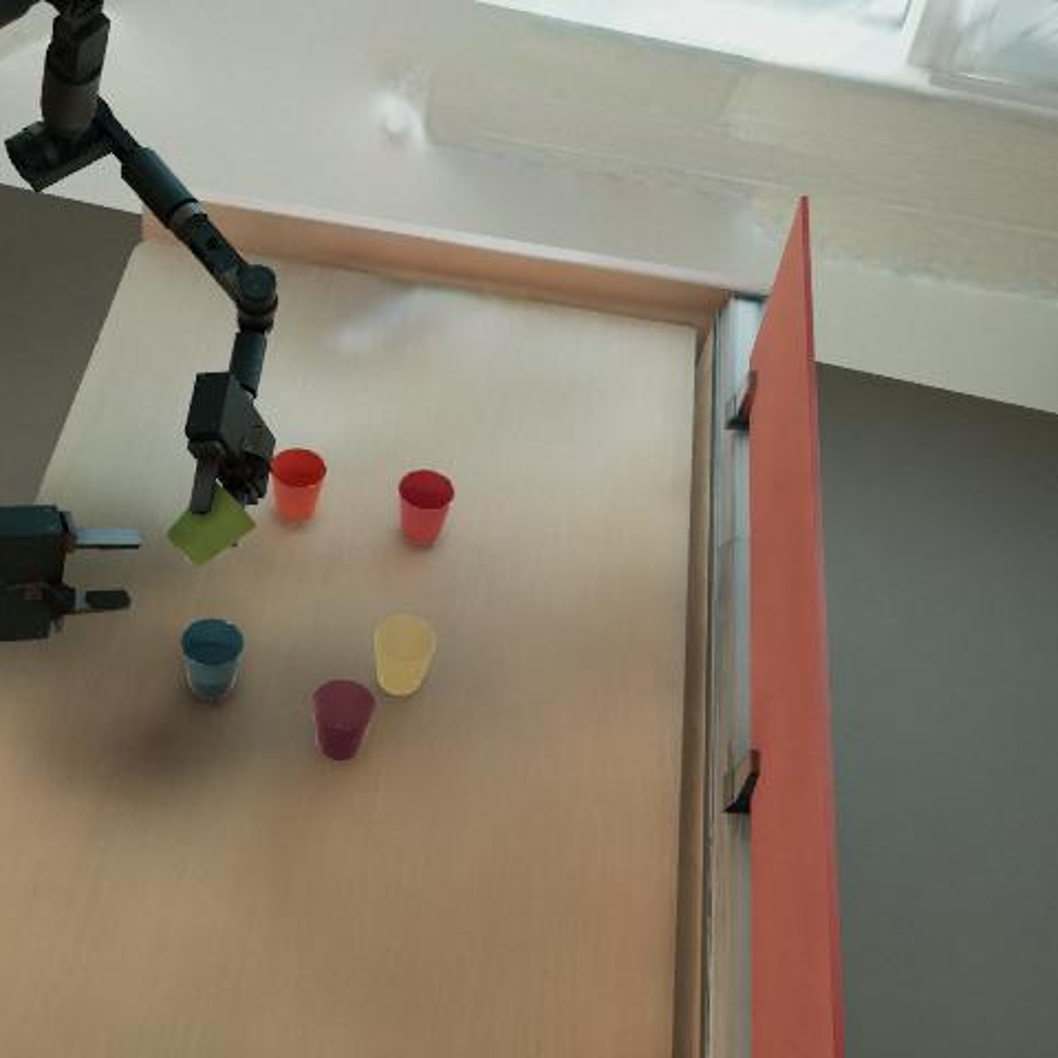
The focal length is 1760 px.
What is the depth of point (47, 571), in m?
1.78
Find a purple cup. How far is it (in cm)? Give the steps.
Pixel: (342, 737)
Endpoints: (343, 678), (343, 760)
Span in the image = 760 - 678 = 82 px
Actual span ≈ 9.9 cm
Distance from the camera = focal length * actual span / span in the image = 1760 * 9.9 / 82 = 212.5 cm
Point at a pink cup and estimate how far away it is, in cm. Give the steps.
Pixel: (426, 512)
Endpoints: (426, 470), (426, 544)
Span in the image = 544 - 470 = 74 px
Actual span ≈ 10.2 cm
Distance from the camera = focal length * actual span / span in the image = 1760 * 10.2 / 74 = 242.6 cm
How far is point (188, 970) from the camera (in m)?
1.95
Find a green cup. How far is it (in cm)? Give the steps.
Pixel: (206, 534)
Endpoints: (180, 552), (239, 502)
Span in the image = sqrt((239 - 180)^2 + (552 - 502)^2) = 77 px
Actual span ≈ 8.8 cm
Distance from the camera = focal length * actual span / span in the image = 1760 * 8.8 / 77 = 201.1 cm
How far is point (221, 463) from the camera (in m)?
2.04
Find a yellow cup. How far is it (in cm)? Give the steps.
Pixel: (411, 653)
Endpoints: (405, 615), (405, 694)
Span in the image = 694 - 615 = 79 px
Actual span ≈ 10.0 cm
Distance from the camera = focal length * actual span / span in the image = 1760 * 10.0 / 79 = 222.8 cm
